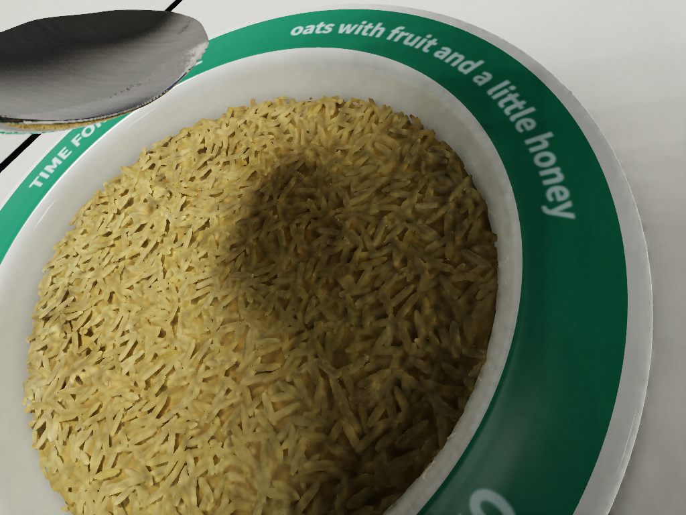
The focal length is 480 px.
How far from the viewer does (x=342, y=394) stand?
0.090 metres

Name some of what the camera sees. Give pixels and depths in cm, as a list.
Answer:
- silver spoon (120, 45): 8.9 cm

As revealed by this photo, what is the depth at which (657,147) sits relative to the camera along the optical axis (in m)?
0.134

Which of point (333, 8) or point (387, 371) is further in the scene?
point (333, 8)

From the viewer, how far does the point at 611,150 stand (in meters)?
0.087

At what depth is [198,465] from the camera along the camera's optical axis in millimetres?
95

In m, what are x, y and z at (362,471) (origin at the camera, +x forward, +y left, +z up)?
(0.083, -0.003, -0.037)

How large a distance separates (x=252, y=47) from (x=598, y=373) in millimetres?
119

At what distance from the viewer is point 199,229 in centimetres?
12.5

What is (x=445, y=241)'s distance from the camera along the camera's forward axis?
0.317ft

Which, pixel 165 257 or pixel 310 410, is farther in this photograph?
pixel 165 257

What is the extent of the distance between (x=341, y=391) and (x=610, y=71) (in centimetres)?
13.3

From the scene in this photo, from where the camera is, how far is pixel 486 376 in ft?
0.253

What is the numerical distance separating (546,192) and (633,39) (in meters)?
0.106

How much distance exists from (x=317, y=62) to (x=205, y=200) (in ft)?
0.155

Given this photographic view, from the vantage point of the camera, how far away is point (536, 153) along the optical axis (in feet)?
0.296

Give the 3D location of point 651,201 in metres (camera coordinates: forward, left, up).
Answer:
(0.127, -0.082, 0.015)
